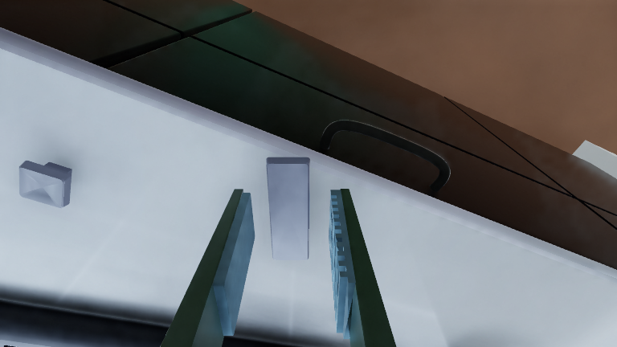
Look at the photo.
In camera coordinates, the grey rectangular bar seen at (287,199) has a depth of 5 inches.
